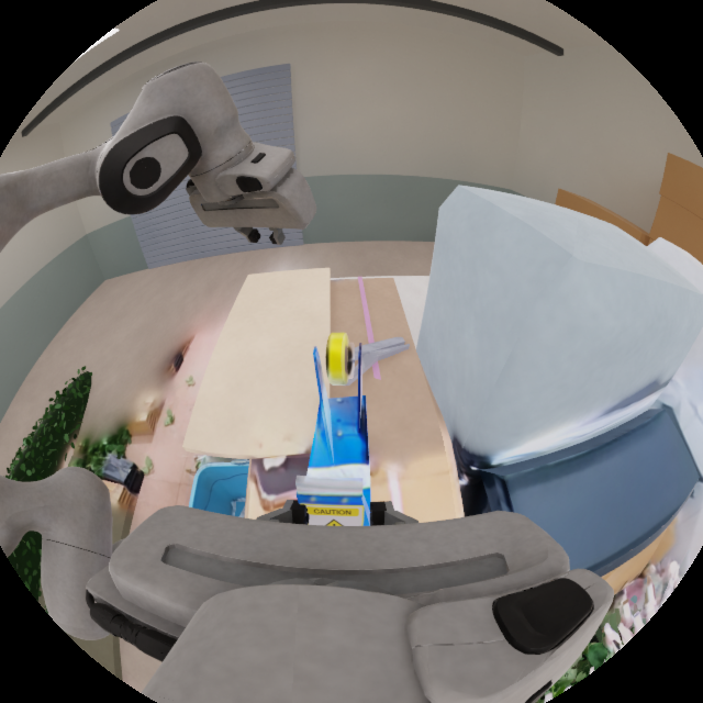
[INFO] distance camera to the blue tape dispenser at (346, 502) (inches): 6.1
[INFO] real distance the blue tape dispenser at (346, 502) to the pale blue-grey block at (557, 320) (inches): 9.2
[INFO] the pale blue-grey block at (557, 320) depth (inches): 8.0
[INFO] the surface at (536, 327) observed depth (inches): 8.8
[INFO] the surface at (168, 594) depth (from camera) (inches): 2.1
